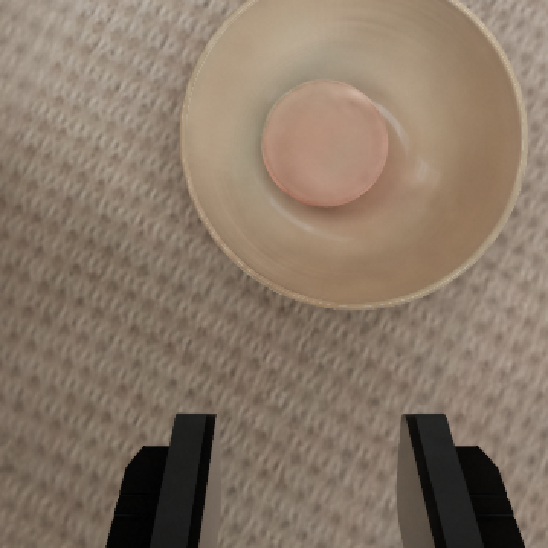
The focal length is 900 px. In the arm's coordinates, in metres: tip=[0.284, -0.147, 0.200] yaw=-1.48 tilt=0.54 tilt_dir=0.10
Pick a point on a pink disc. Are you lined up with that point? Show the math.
Pink disc: at (319, 136)
Where the gripper would land: (297, 361)
Offset right in the picture ≈ 0.009 m
Offset up in the picture ≈ 0.086 m
Picture right, in the arm's axes = (cos(yaw), sin(yaw)) = (cos(-1.48), sin(-1.48)) = (0.091, -0.996)
Picture up, in the arm's axes = (-sin(yaw), cos(yaw)) = (0.996, 0.091)
Move = offset right * picture right + offset up * picture up = 0.009 * (0.091, -0.996) + 0.086 * (0.996, 0.091) = (0.086, -0.001) m
Goal = tip + move = (0.284, -0.147) + (0.086, -0.001) = (0.370, -0.148) m
Distance to move = sqrt(0.086^2 + (-0.001)^2) = 0.086 m
Lined up (within 0.02 m)? 0.086 >= 0.02, so no
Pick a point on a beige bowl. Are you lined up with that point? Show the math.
Beige bowl: at (338, 261)
Where the gripper would land: (297, 361)
Offset right in the picture ≈ 0.015 m
Offset up in the picture ≈ 0.038 m
Picture right, in the arm's axes = (cos(yaw), sin(yaw)) = (cos(-1.48), sin(-1.48)) = (0.091, -0.996)
Picture up, in the arm's axes = (-sin(yaw), cos(yaw)) = (0.996, 0.091)
Move = offset right * picture right + offset up * picture up = 0.015 * (0.091, -0.996) + 0.038 * (0.996, 0.091) = (0.039, -0.011) m
Goal = tip + move = (0.284, -0.147) + (0.039, -0.011) = (0.323, -0.158) m
Distance to move = sqrt(0.039^2 + (-0.011)^2) = 0.041 m
Lined up (within 0.02 m)? 0.041 >= 0.02, so no
